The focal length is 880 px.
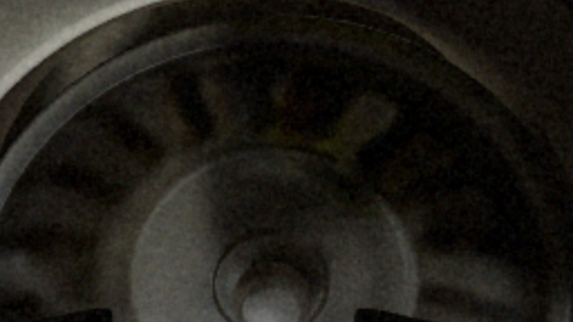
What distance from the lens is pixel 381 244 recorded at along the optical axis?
0.130 m

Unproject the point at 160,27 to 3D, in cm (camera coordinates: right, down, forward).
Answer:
(-1.8, -1.9, 12.6)

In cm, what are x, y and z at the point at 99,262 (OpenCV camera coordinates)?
(-2.7, 1.4, 12.5)

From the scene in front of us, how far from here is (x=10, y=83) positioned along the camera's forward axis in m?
0.104

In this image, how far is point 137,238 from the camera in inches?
5.01

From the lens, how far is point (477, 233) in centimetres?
12.4

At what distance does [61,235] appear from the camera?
0.120 meters

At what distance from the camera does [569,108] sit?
10.8 centimetres

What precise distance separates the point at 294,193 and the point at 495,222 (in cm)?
2.8

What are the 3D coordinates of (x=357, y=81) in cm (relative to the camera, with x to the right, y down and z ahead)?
(0.9, -1.0, 11.4)

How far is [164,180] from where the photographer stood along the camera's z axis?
4.88 inches

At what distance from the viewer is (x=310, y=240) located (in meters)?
0.129

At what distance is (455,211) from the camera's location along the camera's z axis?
124 mm
